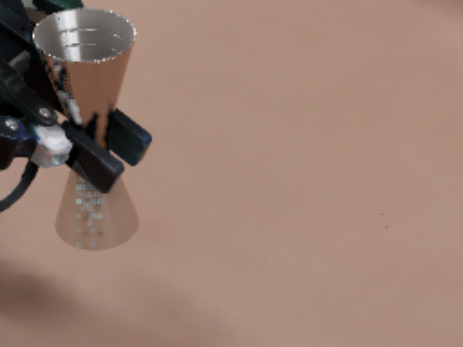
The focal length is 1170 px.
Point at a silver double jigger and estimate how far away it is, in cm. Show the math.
Position in the image: (64, 38)
Endpoints: (65, 115), (90, 7)
Span in pixels = √((90 − 65)² + (115 − 7)²) = 111 px
Actual span ≈ 5.3 cm
Distance = focal length × actual span / span in pixels = 1170 × 5.3 / 111 = 55.9 cm
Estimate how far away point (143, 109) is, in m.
0.822
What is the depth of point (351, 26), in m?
0.921
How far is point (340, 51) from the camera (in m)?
0.893
